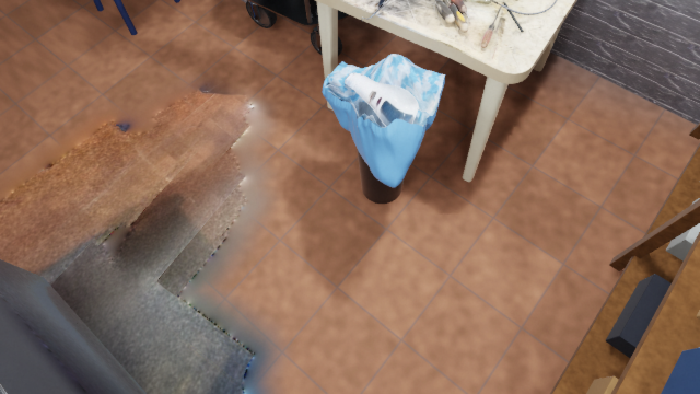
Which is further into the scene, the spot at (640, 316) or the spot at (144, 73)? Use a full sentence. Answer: Comparing how far the spot at (640, 316) and the spot at (144, 73) are from the camera, the farther is the spot at (144, 73).
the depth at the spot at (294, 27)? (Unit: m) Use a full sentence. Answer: From where the picture was taken, the spot at (294, 27) is about 2.27 meters away.
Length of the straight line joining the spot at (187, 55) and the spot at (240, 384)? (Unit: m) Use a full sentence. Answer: In the real scene, the spot at (187, 55) and the spot at (240, 384) are separated by 1.59 meters, point to point.
